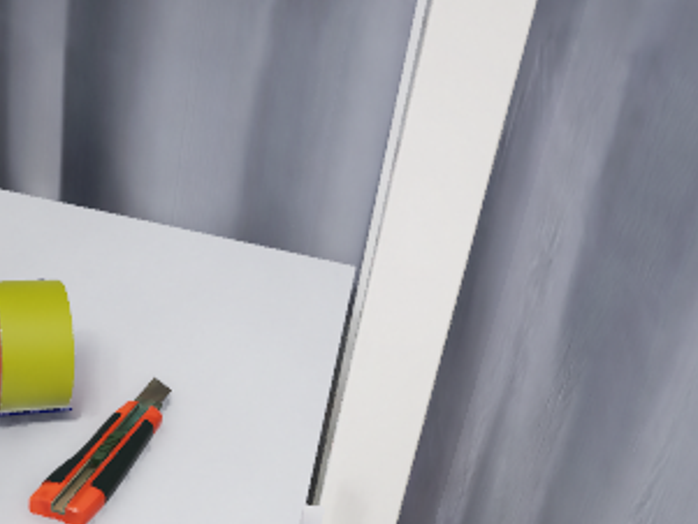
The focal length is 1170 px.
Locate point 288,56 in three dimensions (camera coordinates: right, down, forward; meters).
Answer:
(-0.053, -0.188, 1.108)

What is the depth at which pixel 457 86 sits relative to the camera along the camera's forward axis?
526 millimetres

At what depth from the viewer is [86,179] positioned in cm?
115.1

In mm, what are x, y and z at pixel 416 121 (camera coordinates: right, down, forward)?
(31, -63, 535)

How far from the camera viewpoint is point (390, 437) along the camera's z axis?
2.024 ft

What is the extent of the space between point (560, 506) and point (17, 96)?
0.690m

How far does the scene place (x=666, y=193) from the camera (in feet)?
3.592

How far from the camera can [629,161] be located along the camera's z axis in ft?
3.475

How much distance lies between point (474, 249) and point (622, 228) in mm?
154

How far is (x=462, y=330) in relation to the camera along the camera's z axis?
1.195m

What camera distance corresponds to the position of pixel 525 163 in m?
1.075

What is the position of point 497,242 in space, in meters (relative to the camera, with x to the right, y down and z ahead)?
(0.143, -0.019, 1.125)

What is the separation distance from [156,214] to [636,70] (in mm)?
472

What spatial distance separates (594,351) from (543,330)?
6.3 cm

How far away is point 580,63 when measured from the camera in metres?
1.007

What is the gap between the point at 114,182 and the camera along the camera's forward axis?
3.774 feet
